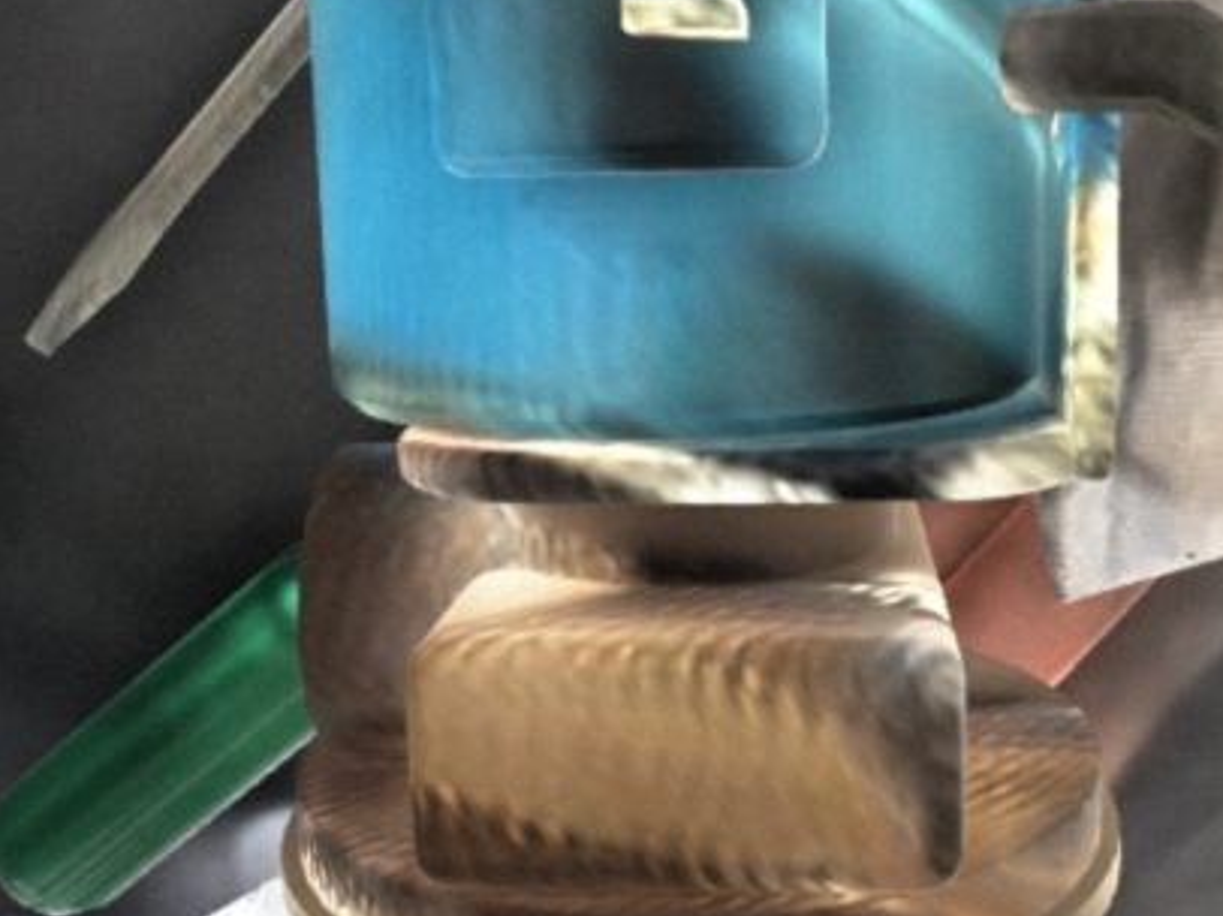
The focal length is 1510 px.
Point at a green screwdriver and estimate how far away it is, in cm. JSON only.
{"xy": [149, 781], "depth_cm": 19.0}
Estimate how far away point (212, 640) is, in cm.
18.9
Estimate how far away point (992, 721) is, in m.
0.092
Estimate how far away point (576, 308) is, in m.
0.068
